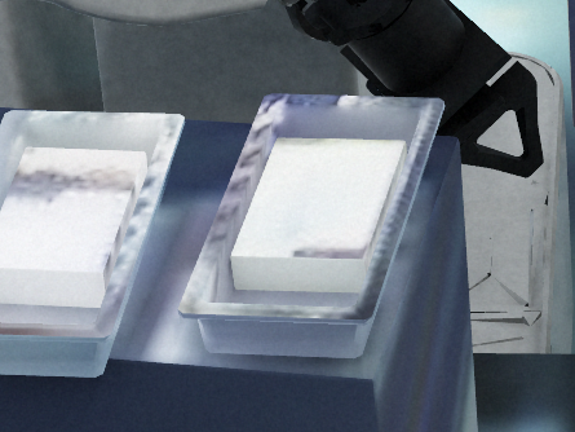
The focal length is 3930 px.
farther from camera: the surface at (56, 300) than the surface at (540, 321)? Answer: no
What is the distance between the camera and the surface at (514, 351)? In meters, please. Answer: The distance from the camera to the surface at (514, 351) comes out to 2.45 m.
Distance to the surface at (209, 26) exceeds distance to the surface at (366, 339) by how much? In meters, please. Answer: Depth-wise, the surface at (209, 26) exceeds the surface at (366, 339) by 0.56 m.
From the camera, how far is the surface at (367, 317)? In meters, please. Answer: Seen from the camera, the surface at (367, 317) lies at a depth of 1.75 m.
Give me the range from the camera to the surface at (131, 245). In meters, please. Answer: The camera depth at the surface at (131, 245) is 1.81 m.
